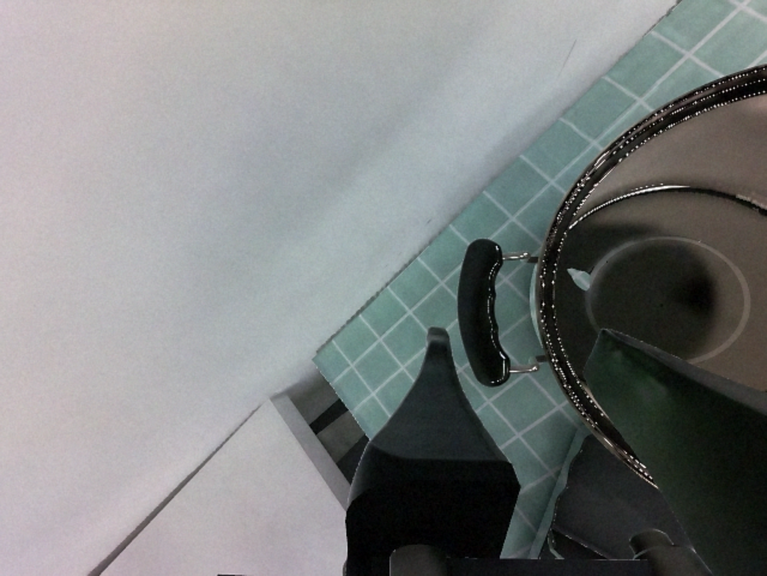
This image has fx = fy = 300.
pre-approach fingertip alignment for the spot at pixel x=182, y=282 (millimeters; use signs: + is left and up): +140, +15
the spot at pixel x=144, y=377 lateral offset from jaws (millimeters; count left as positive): +189
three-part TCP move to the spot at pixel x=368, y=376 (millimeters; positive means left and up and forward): +74, -165, +173
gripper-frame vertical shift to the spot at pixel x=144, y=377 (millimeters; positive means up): -50
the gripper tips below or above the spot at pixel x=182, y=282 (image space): below
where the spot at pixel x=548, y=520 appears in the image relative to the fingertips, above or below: below
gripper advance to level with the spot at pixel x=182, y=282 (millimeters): 23
